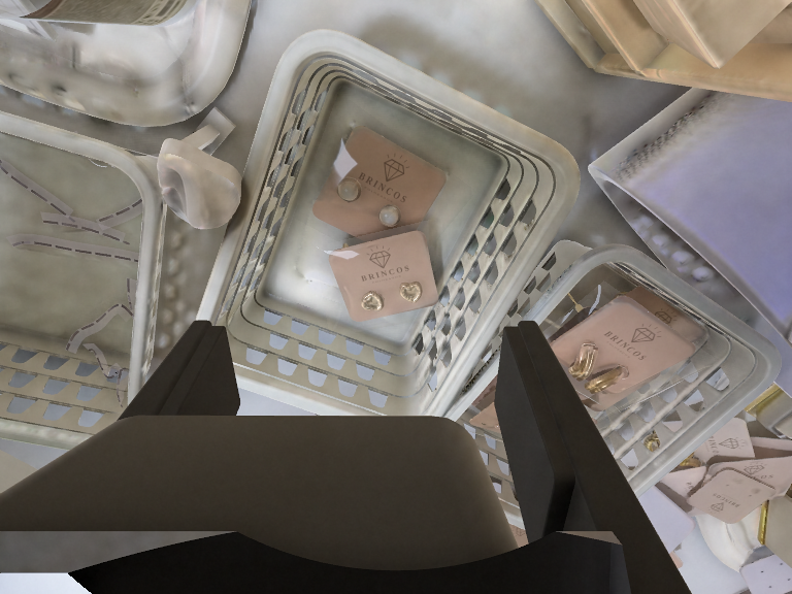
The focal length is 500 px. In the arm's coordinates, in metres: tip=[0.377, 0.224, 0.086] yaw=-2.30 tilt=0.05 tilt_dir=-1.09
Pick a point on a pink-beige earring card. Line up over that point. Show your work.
Pink-beige earring card: at (738, 502)
Where the gripper would land: (376, 192)
Error right in the picture ≈ 0.237 m
Error up in the picture ≈ -0.208 m
Picture right, in the arm's axes = (cos(yaw), sin(yaw)) = (cos(-2.30), sin(-2.30)) = (-0.666, -0.746)
Picture up, in the arm's axes = (-sin(yaw), cos(yaw)) = (0.746, -0.666)
Move = error right × picture right + error up × picture up = 0.237 × (-0.666, -0.746) + (-0.208) × (0.746, -0.666) = (-0.313, -0.038) m
New position = tip + move = (0.377, 0.224) + (-0.313, -0.038) = (0.064, 0.186) m
Distance to move = √((-0.313)² + (-0.038)²) = 0.315 m
Lined up to begin with (within 0.02 m)? 0.315 ≥ 0.02, so no
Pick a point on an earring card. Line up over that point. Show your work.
Earring card: at (360, 155)
Where the gripper would land: (376, 192)
Error right in the picture ≈ -0.008 m
Error up in the picture ≈ 0.017 m
Picture right, in the arm's axes = (cos(yaw), sin(yaw)) = (cos(-2.30), sin(-2.30)) = (-0.666, -0.746)
Picture up, in the arm's axes = (-sin(yaw), cos(yaw)) = (0.746, -0.666)
Move = error right × picture right + error up × picture up = -0.008 × (-0.666, -0.746) + 0.017 × (0.746, -0.666) = (0.018, -0.005) m
New position = tip + move = (0.377, 0.224) + (0.018, -0.005) = (0.395, 0.219) m
Distance to move = √(0.018² + (-0.005)²) = 0.019 m
Lined up to begin with (within 0.02 m)? 0.019 < 0.02, so yes
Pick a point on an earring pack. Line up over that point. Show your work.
Earring pack: at (358, 289)
Where the gripper would land: (376, 192)
Error right in the picture ≈ -0.010 m
Error up in the picture ≈ -0.047 m
Picture right, in the arm's axes = (cos(yaw), sin(yaw)) = (cos(-2.30), sin(-2.30)) = (-0.666, -0.746)
Picture up, in the arm's axes = (-sin(yaw), cos(yaw)) = (0.746, -0.666)
Move = error right × picture right + error up × picture up = -0.010 × (-0.666, -0.746) + (-0.047) × (0.746, -0.666) = (-0.028, 0.039) m
New position = tip + move = (0.377, 0.224) + (-0.028, 0.039) = (0.349, 0.263) m
Distance to move = √((-0.028)² + 0.039²) = 0.048 m
Lined up to begin with (within 0.02 m)? 0.048 ≥ 0.02, so no
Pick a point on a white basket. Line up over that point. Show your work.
White basket: at (85, 173)
Where the gripper would land: (376, 192)
Error right in the picture ≈ -0.143 m
Error up in the picture ≈ 0.007 m
Picture right, in the arm's axes = (cos(yaw), sin(yaw)) = (cos(-2.30), sin(-2.30)) = (-0.666, -0.746)
Picture up, in the arm's axes = (-sin(yaw), cos(yaw)) = (0.746, -0.666)
Move = error right × picture right + error up × picture up = -0.143 × (-0.666, -0.746) + 0.007 × (0.746, -0.666) = (0.100, 0.102) m
New position = tip + move = (0.377, 0.224) + (0.100, 0.102) = (0.477, 0.326) m
Distance to move = √(0.100² + 0.102²) = 0.143 m
Lined up to begin with (within 0.02 m)? 0.143 ≥ 0.02, so no
